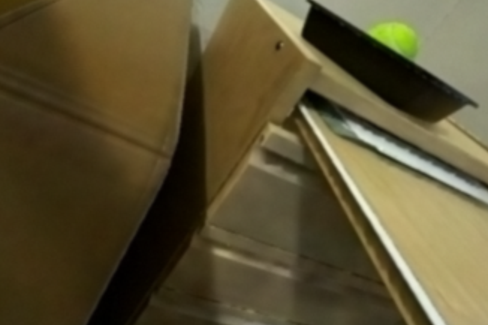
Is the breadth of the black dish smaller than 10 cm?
Yep
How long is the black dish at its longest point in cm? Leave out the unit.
20
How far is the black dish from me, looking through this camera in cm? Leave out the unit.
32
